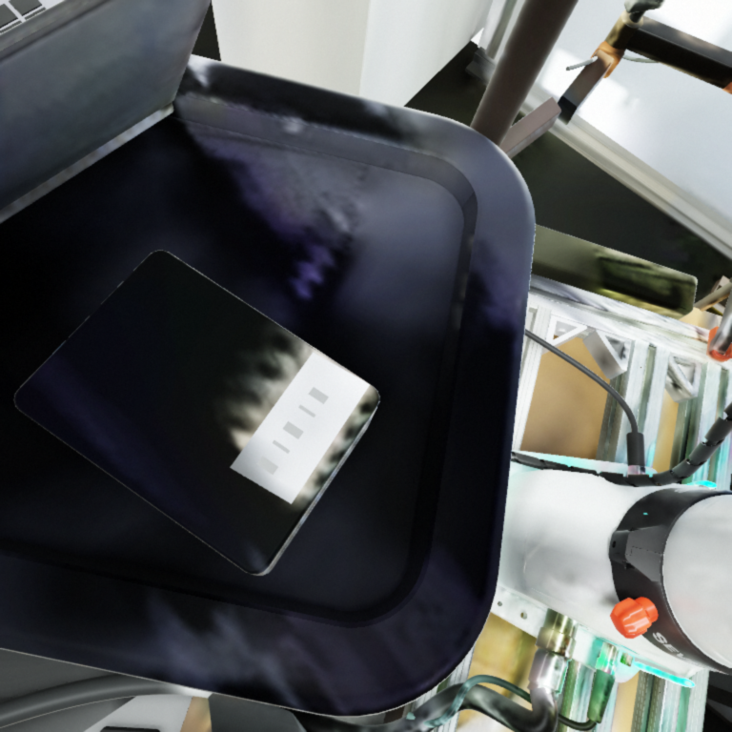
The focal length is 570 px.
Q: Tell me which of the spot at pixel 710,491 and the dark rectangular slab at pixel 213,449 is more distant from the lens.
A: spot at pixel 710,491
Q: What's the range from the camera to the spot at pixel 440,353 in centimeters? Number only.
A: 38
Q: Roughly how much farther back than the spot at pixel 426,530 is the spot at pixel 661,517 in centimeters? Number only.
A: 7
